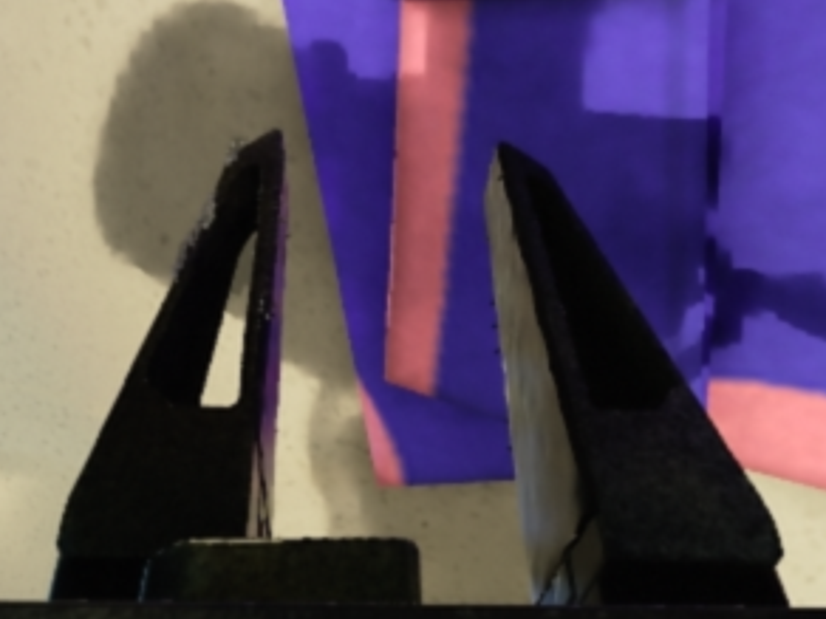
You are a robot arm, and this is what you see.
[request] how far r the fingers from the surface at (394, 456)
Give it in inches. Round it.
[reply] My estimate: 5 in.
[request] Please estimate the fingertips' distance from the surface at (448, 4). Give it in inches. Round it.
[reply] Approximately 2 in.
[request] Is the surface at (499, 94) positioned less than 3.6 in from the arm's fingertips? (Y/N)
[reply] Y
